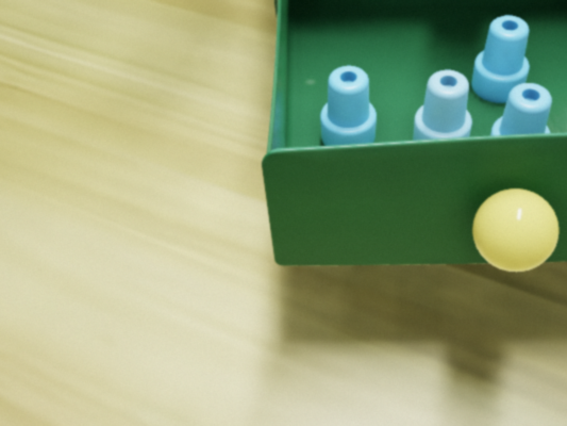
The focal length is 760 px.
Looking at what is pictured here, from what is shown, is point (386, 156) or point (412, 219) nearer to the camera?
point (386, 156)

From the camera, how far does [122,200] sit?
462 millimetres

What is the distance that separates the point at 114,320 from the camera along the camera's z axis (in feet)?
1.344

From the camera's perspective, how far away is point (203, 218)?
45.0cm

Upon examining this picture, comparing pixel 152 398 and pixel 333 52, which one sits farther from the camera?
pixel 333 52

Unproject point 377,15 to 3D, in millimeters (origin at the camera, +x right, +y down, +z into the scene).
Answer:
(53, -112, 427)

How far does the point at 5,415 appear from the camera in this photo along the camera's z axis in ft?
1.243

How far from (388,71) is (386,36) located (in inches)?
1.14

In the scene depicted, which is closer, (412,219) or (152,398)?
(412,219)

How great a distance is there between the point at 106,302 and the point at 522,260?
0.235 metres

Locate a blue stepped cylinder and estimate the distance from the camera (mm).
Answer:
(506,32), 352 mm

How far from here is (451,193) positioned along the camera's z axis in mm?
288

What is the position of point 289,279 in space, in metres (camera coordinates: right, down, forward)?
(0.004, 0.037, 0.419)

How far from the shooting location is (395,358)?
384 mm

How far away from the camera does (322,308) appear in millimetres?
406

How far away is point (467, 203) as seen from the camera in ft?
0.958

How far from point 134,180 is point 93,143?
0.046 m

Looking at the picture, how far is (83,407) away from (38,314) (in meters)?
0.064
